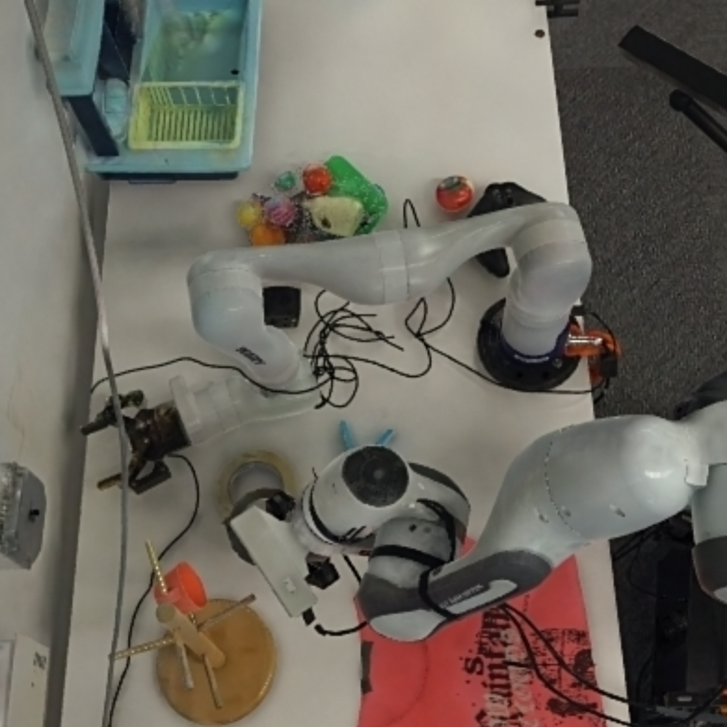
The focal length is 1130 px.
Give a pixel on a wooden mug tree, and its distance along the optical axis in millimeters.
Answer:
(220,677), 1567 millimeters

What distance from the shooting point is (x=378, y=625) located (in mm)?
1226

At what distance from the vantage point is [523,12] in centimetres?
198.7

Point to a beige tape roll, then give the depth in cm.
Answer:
(224, 480), 166.2 cm

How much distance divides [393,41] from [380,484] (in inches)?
41.00

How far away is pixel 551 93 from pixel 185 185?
25.37 inches

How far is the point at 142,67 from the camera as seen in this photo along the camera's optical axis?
1.861 meters

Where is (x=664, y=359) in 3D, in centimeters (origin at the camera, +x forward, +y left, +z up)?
(250.7, -66.4, 0.9)

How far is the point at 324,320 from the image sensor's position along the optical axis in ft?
5.742

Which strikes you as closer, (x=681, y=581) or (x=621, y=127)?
(x=681, y=581)

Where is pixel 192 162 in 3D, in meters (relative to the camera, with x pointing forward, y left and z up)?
(1.779, 0.272, 0.319)

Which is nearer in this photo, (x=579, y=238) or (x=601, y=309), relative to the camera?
(x=579, y=238)

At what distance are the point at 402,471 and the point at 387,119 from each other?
87.6 cm

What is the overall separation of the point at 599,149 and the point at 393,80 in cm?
93.5

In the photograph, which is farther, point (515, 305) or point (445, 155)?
point (445, 155)

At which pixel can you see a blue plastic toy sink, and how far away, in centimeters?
(181, 43), 199.0 centimeters

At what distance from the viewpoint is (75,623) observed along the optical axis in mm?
1619

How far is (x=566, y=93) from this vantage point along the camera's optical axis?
9.150ft

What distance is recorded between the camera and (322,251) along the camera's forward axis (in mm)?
1400

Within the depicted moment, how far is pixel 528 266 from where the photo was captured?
142.4 centimetres
